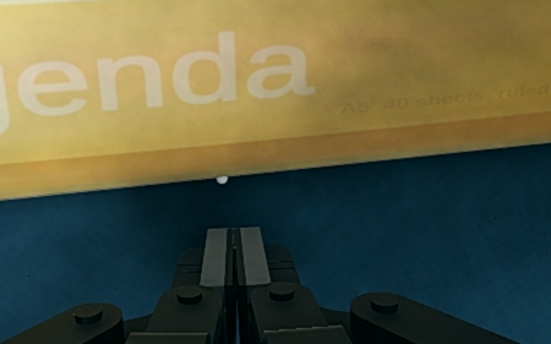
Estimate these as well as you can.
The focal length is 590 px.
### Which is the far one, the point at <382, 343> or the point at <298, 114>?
point at <298, 114>

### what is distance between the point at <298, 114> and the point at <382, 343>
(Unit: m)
0.069

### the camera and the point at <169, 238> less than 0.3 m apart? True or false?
True.

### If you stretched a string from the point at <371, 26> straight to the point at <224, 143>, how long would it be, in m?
0.048

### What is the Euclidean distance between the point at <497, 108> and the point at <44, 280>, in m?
0.134

